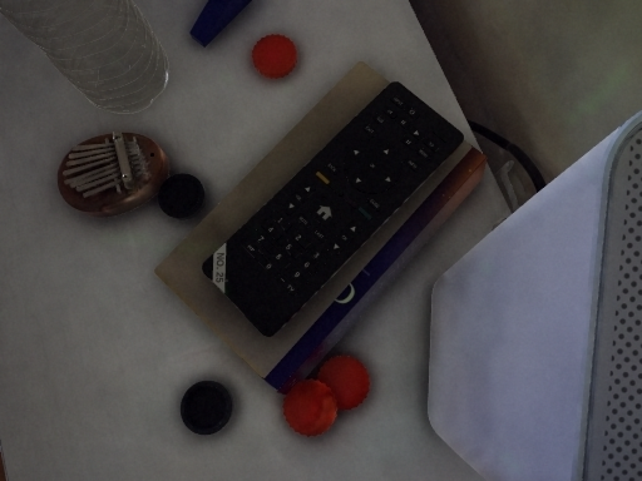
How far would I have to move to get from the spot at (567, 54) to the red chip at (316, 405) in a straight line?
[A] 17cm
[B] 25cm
B
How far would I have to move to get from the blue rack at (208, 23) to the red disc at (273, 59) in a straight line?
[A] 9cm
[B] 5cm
B
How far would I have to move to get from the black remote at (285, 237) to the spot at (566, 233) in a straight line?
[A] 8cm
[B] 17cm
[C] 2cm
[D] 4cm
B
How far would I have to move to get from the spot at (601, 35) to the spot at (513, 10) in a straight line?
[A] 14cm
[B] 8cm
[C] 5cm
B
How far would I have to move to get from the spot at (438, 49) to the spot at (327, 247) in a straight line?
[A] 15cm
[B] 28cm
B
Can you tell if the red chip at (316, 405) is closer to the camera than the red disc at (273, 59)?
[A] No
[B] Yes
B
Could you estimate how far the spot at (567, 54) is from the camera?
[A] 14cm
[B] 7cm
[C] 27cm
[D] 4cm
C
